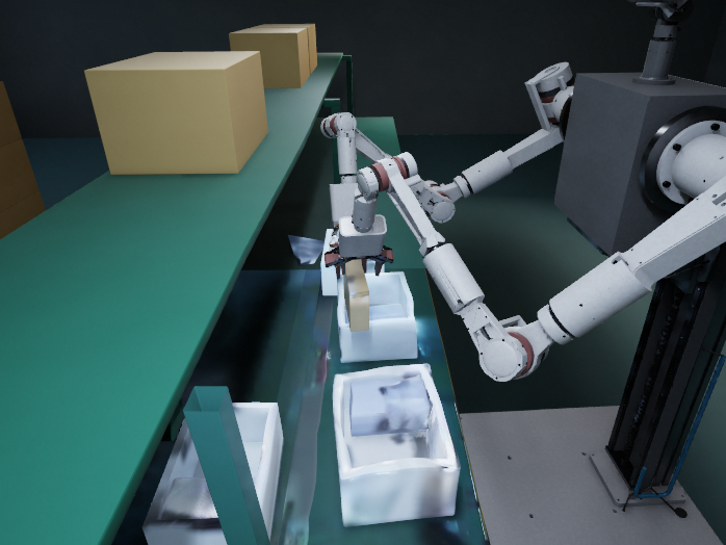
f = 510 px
<question>Nearer to camera: the green upright post located at <240, 507>, or point <588, 229>?</question>
<answer>The green upright post located at <240, 507>.</answer>
<question>Nearer to camera: the pale blue packet located at <369, 408>, or the white box located at <425, 484>?</question>
<answer>The white box.</answer>
<question>Nearer to camera: point <677, 517>, or point <462, 438>?</question>
<answer>Point <462, 438>.</answer>
<question>Nearer to camera: point <695, 243>, or point <450, 397>?</question>
<answer>Point <695, 243>.</answer>
<question>Nearer to camera: point <425, 539>, or point <379, 265>?</question>
<answer>Point <425, 539>.</answer>
